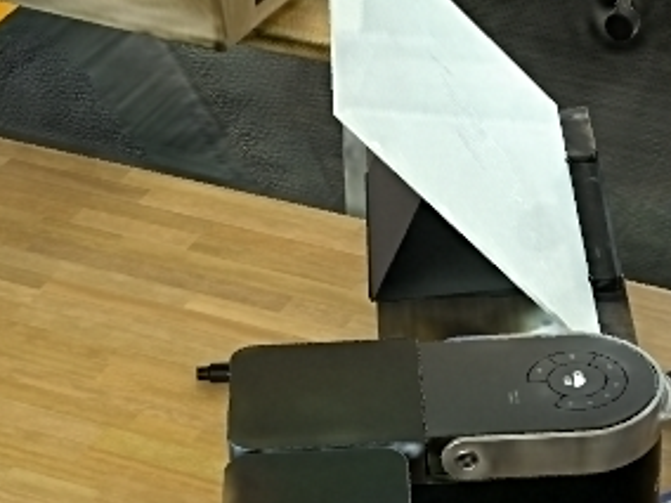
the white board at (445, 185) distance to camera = 1.78 m
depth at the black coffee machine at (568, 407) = 1.60 m
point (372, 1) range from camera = 1.92 m
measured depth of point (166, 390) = 2.16 m
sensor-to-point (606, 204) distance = 2.00 m
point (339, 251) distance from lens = 2.34 m
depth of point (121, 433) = 2.11 m
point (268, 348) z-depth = 1.67 m
